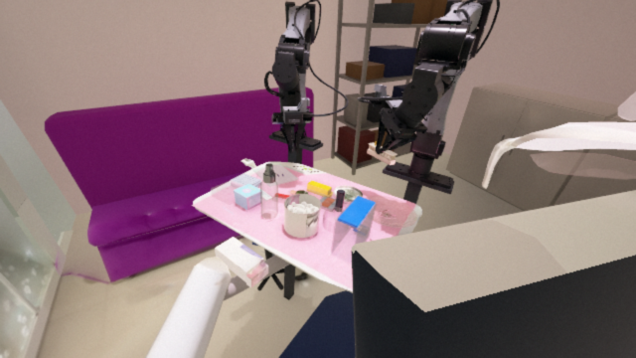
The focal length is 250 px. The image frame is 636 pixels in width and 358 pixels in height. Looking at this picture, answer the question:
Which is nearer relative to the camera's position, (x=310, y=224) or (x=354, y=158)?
(x=310, y=224)

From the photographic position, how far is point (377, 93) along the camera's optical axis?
1.912 ft

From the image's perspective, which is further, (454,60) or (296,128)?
(296,128)

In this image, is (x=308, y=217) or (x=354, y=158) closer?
(x=308, y=217)

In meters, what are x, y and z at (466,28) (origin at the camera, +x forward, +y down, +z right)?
(0.413, -0.247, 0.243)

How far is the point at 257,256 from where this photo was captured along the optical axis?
1.541 ft

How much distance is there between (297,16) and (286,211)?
1.897 ft

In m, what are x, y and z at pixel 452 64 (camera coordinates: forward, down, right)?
(0.451, -0.205, 0.240)

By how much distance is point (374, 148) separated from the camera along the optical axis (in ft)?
2.026

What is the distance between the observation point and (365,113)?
2.443 m

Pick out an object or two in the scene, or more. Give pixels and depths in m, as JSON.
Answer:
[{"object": "metal jar", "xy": [310, 228], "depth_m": 0.496}, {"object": "clear blue-lidded dispenser box", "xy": [358, 228], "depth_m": 0.413}, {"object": "light blue square box", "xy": [250, 199], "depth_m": 0.561}, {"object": "clear pump spray bottle", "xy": [271, 213], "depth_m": 0.539}]

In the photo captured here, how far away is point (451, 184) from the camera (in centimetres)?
74.8

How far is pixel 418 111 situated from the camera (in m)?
0.431

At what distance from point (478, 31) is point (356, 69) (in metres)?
1.761

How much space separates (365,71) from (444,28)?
5.832 feet

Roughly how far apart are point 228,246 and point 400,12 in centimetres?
228.4

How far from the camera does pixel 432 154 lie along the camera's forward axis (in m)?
0.722

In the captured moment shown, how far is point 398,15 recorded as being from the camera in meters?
2.046
